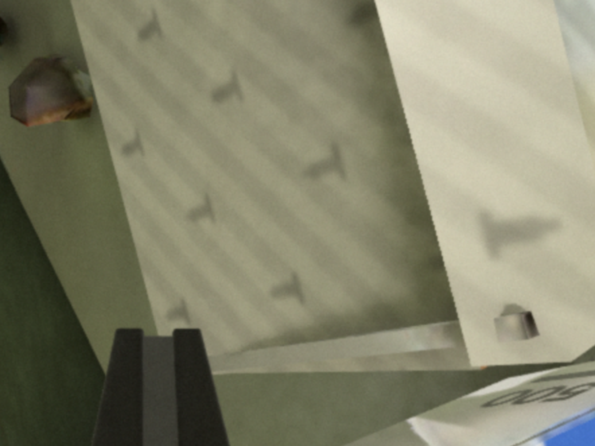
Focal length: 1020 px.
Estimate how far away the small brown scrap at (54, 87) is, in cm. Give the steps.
Actual span ~ 3.9 cm
Opposite edges: (9, 94), (88, 83)
Span in the image = sqrt((88 - 9)**2 + (94 - 83)**2) = 80 px
Distance = focal length * actual span / span in the image = 1020 * 3.9 / 80 = 49.7 cm
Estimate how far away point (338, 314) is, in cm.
20.2
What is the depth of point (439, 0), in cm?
15.8
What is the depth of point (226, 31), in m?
0.207
